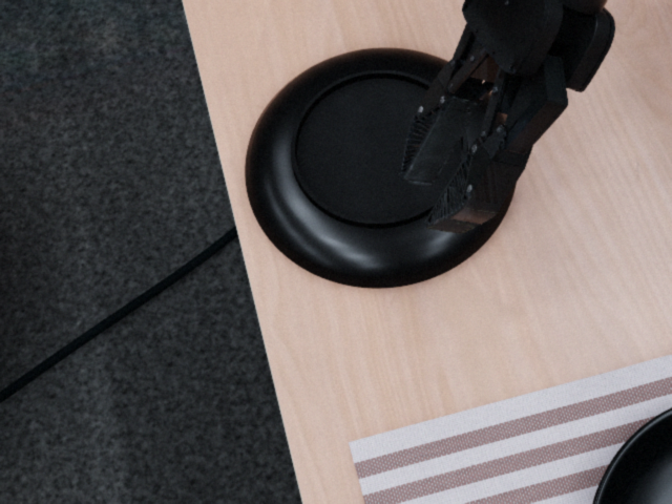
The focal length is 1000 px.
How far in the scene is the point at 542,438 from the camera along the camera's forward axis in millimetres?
677

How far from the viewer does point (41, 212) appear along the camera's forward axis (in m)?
1.436

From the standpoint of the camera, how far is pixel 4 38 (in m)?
1.568

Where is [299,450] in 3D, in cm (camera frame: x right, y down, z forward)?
(-2.5, 13.7, 69.1)

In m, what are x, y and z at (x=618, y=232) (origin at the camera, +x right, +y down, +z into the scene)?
(0.208, -0.014, 0.736)

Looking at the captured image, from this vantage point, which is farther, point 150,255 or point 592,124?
point 150,255

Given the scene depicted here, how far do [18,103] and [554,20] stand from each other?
3.760 feet

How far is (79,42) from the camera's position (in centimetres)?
155.2

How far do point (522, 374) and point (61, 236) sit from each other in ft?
2.930

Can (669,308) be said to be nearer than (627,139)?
Yes

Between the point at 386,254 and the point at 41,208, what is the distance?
85.3 cm

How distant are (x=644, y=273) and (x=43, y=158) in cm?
100.8

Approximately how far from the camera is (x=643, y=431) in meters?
0.635

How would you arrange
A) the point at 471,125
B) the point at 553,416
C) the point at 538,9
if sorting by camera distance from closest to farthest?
the point at 538,9
the point at 553,416
the point at 471,125

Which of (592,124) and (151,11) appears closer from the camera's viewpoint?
(592,124)

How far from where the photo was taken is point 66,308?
1.372 meters

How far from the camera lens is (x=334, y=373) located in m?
0.711

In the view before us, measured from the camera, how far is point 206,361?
4.343ft

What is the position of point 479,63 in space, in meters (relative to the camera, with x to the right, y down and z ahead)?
(0.088, -0.116, 0.614)

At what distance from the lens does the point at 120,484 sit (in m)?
1.268

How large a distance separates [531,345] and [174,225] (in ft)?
2.622

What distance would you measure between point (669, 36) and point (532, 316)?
0.266 meters

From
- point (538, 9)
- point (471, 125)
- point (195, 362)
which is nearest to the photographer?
point (538, 9)
